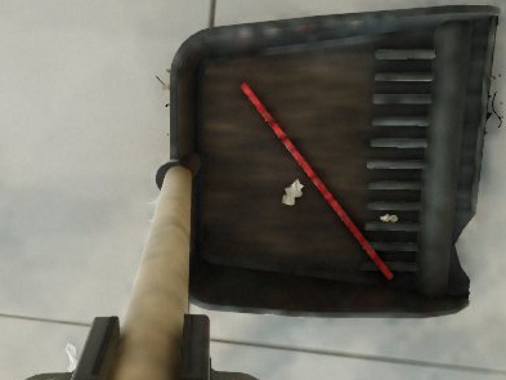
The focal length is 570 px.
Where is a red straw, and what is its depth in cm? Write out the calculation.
Position in the image: (374, 256)
Edge pixels: (243, 85), (390, 278)
Apparent span = sqrt((390 - 243)^2 + (278 - 85)^2) = 243 px
True span: about 21.3 cm
Depth = focal length * true span / apparent span = 570 * 21.3 / 243 = 50.0 cm
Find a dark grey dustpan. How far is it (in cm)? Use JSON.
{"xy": [415, 144], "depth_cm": 48.3}
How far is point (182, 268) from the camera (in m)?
0.211
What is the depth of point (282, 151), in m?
0.499
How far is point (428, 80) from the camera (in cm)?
47.3
